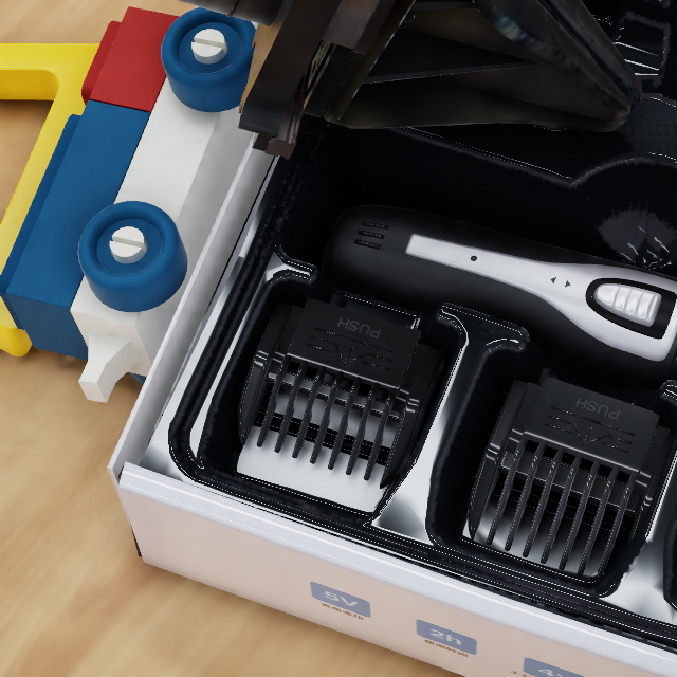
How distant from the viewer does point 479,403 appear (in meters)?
0.69

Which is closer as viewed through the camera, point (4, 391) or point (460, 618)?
point (460, 618)

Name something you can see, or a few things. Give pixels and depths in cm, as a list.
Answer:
- guide comb [298,340]: 69.5 cm

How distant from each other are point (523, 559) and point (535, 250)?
0.284ft

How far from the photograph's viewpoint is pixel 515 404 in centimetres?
68.6

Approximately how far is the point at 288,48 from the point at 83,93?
12.3 cm

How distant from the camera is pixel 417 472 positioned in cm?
67.1

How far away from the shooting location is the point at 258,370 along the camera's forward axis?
0.69 meters

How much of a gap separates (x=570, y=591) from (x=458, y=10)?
148mm

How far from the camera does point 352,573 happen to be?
0.65 m

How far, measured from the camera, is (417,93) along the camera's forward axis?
2.258 feet

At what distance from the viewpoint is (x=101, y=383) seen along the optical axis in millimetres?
702

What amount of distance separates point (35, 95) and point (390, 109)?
141 mm

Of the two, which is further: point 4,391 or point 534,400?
point 4,391

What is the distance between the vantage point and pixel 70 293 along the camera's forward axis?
0.70 metres

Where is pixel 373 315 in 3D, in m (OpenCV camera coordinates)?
(0.010, -0.006, 0.707)

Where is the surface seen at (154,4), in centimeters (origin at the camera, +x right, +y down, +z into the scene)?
(-5.6, -10.1, 79.7)
